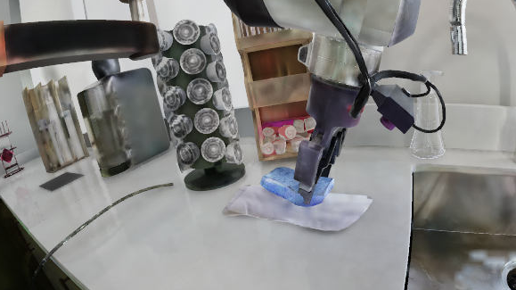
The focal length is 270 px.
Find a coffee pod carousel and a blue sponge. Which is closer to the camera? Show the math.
Coffee pod carousel: at (189, 55), depth: about 47.3 cm
Blue sponge: at (269, 181), depth: about 41.9 cm
Compare the depths: 41.9 < 47.3
Closer to the camera: blue sponge
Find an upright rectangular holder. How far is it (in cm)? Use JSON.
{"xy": [36, 95], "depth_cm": 114.0}
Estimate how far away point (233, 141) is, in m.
0.62
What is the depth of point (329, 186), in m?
0.40
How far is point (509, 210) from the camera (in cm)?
37.4
